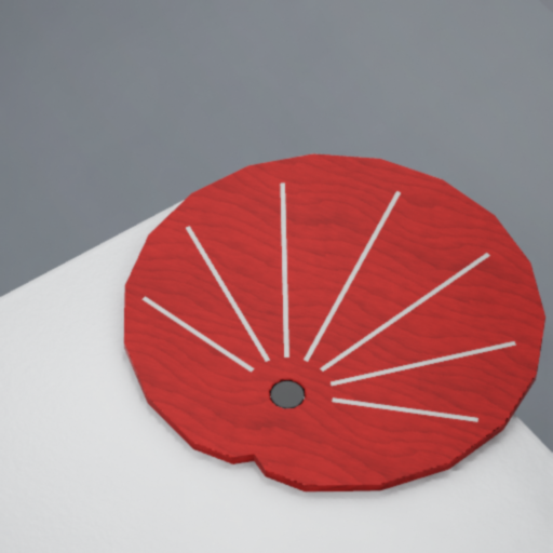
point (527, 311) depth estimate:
91cm.
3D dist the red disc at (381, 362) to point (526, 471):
7cm.
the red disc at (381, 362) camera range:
89cm.
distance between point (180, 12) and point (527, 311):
126cm.
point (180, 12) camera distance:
213cm.
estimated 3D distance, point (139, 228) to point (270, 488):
14cm.
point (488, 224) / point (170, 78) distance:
116cm.
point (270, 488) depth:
86cm.
